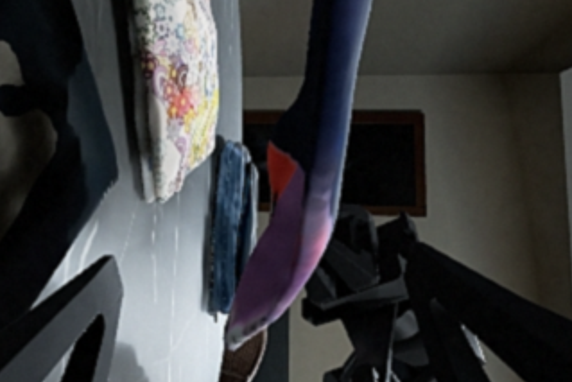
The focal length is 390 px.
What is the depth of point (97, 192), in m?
0.255
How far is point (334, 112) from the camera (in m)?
0.107
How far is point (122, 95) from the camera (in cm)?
36.2
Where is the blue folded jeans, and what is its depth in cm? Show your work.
Pixel: (221, 260)
Opposite edges: (216, 313), (236, 141)
Span in the image = √((236 − 216)² + (313 − 141)²) = 173 px
Actual span ≈ 32.0 cm
Depth = focal length × actual span ÷ span in the image = 390 × 32.0 ÷ 173 = 72.1 cm
